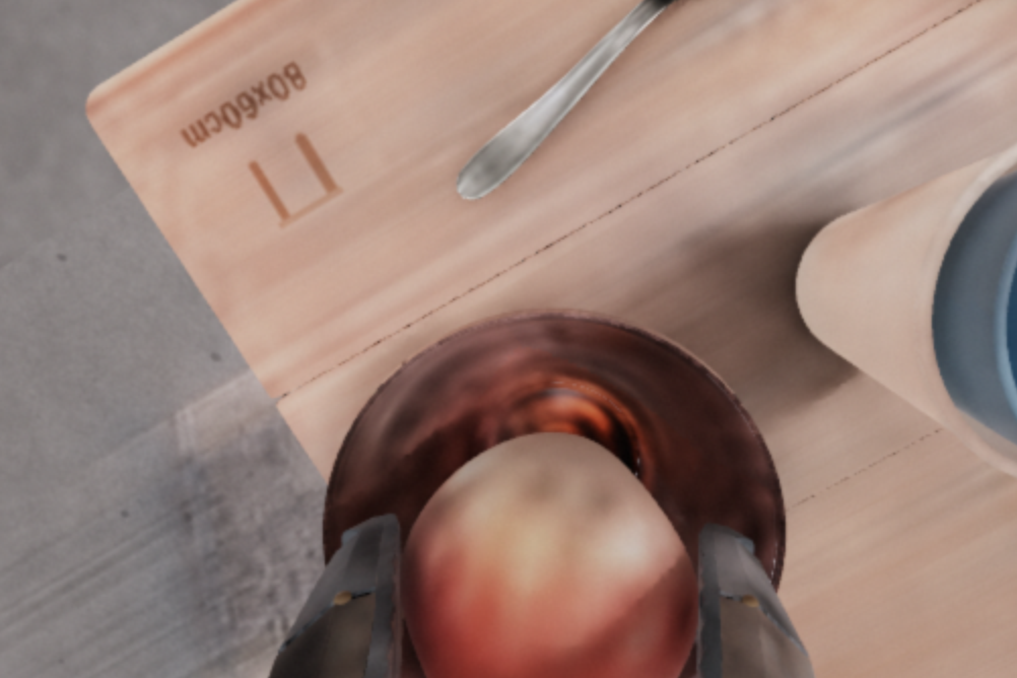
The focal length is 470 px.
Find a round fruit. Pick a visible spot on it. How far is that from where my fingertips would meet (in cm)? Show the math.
Where the fingertips would meet: at (551, 548), depth: about 14.6 cm
Round fruit: at (545, 646), depth: about 10.0 cm
Forward = object depth - fingertip depth = 10.0 - 14.6 = -4.6 cm
Right of the fingertips: about 0.0 cm
Down from the fingertips: about -0.4 cm
Straight-line distance = sqrt(forward^2 + right^2 + down^2) = sqrt((-4.6)^2 + 0.0^2 + (-0.4)^2) = 4.6 cm
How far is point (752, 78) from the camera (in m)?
0.190
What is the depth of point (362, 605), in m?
0.093
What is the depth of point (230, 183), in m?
0.194
